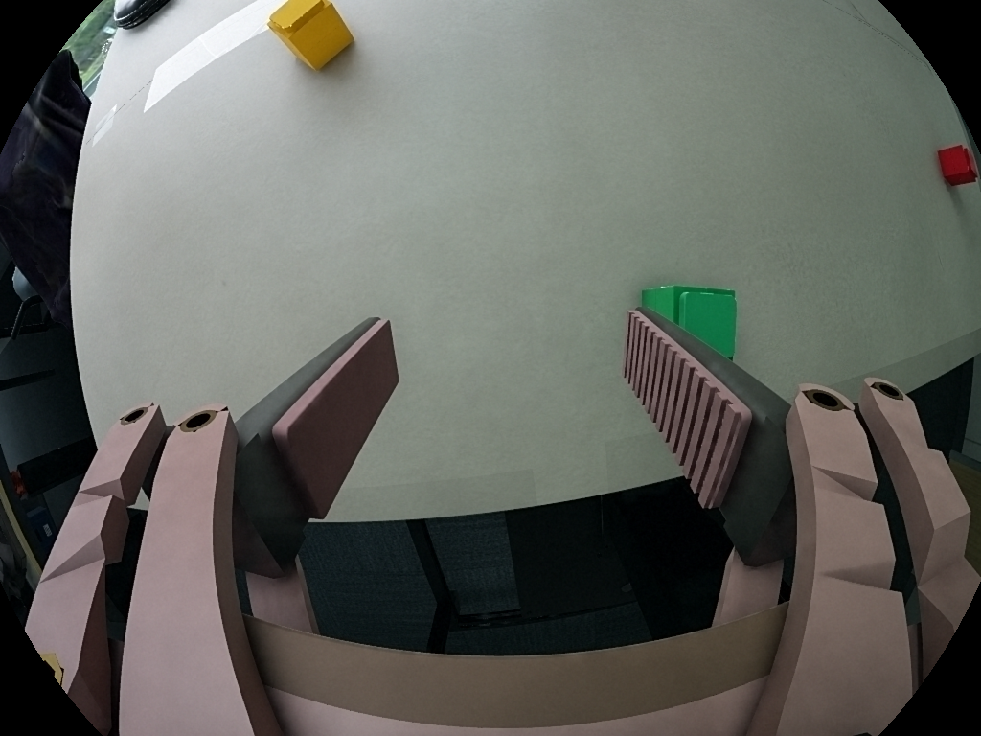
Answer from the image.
<question>Could you tell me the side and height adjustment to line the gripper up with the yellow cube at pixel (319, 35) in centimeters? A rough figure will do. Count left and up as positive.</question>
<answer>(11, 16)</answer>
<question>What's the approach distance from the fingertips to the yellow cube at pixel (319, 35) in centimeters? A rough figure will do.</question>
<answer>9</answer>
<question>From fingertips to the spot at (181, 363), what's the distance in centimeters? A rough figure will do.</question>
<answer>23</answer>
<question>Please report the left/right offset of the spot at (448, 470) from the gripper. Answer in centimeters. A rough figure will do. Use signs: + is left.</question>
<answer>3</answer>
